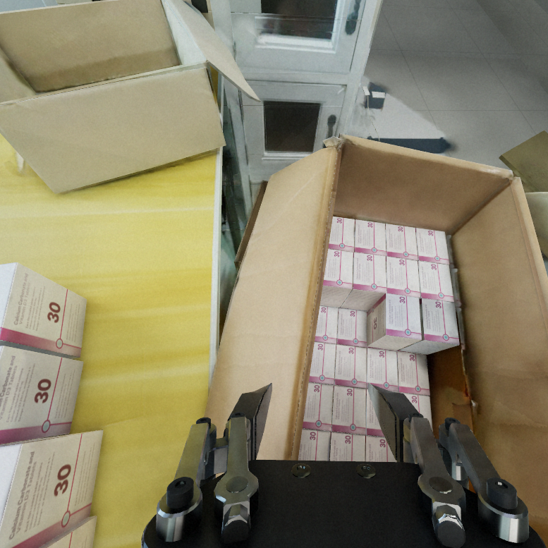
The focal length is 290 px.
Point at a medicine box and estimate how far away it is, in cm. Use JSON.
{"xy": [438, 331], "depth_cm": 40.0}
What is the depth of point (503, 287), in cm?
33.8
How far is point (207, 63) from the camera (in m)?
0.353
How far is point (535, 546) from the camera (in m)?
0.064
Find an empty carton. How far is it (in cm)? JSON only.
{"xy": [91, 89], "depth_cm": 31.4}
